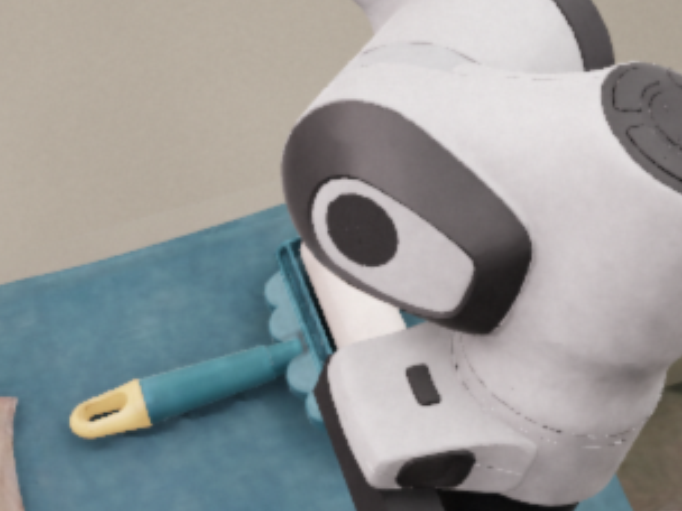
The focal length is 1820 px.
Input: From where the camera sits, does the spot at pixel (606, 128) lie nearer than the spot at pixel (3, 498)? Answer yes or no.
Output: yes
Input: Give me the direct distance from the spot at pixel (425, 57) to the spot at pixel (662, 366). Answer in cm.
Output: 15 cm
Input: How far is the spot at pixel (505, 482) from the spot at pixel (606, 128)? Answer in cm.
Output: 17 cm
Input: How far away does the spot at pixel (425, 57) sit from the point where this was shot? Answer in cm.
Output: 72 cm
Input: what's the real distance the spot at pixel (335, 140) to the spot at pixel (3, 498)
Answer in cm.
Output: 50 cm
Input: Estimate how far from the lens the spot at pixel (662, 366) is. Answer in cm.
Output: 72 cm
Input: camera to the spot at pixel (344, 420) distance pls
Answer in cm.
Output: 75 cm
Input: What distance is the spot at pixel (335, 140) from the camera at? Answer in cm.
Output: 70 cm
